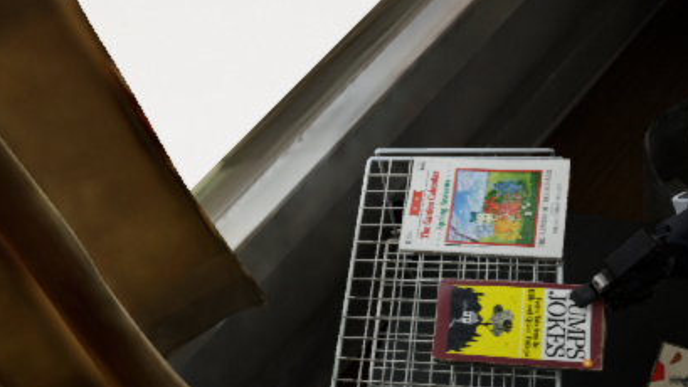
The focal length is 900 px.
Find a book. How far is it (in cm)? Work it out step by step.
Pixel: (460, 224)
Edges: (407, 201), (566, 211)
Size in pixels = sqrt((566 - 407)**2 + (211 - 201)**2) = 159 px
Actual size ~ 19.2 cm
Depth = focal length * actual size / size in pixels = 900 * 19.2 / 159 = 108.7 cm
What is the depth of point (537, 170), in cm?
109.4
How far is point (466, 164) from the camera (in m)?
1.124
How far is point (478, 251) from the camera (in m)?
1.063
